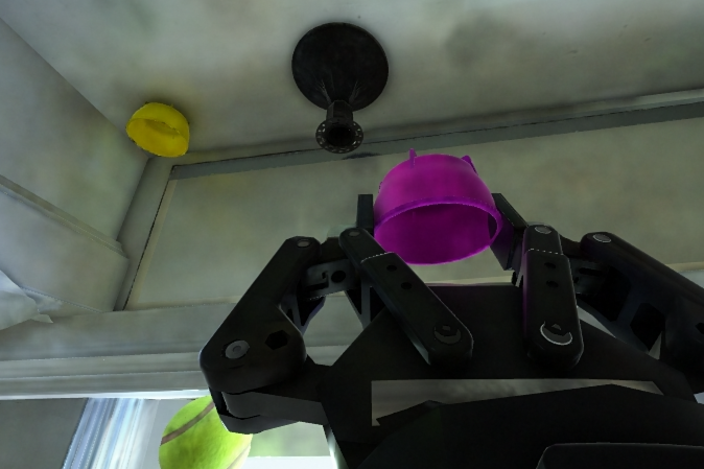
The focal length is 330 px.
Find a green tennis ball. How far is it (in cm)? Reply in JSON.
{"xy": [197, 436], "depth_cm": 22.9}
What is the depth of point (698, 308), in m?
0.087
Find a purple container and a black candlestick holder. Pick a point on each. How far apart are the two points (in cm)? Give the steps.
Purple container: pixel (452, 220), depth ≈ 17.9 cm
Black candlestick holder: pixel (349, 52), depth ≈ 30.5 cm
Gap across the image ≈ 17.2 cm
Depth gap = 30.5 − 17.9 = 12.6 cm
Total distance = √(gap across the image² + depth gap²) = √(17.2² + 12.6²) = 21.3 cm
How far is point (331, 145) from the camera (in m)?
0.298
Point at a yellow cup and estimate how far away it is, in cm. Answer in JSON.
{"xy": [147, 133], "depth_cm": 38.0}
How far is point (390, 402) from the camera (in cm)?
6.7
